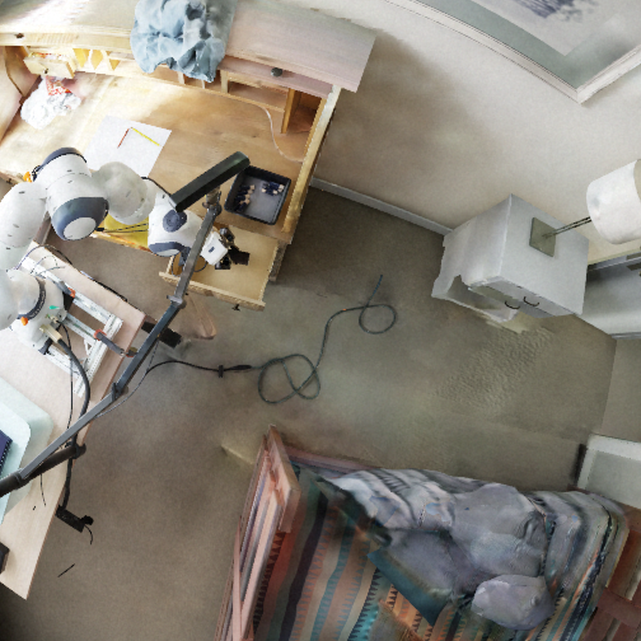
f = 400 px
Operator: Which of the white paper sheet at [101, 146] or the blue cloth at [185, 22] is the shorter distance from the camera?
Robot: blue cloth
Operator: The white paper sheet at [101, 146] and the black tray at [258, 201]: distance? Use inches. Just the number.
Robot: 24.2
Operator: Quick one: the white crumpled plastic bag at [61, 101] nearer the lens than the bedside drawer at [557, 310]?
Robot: yes
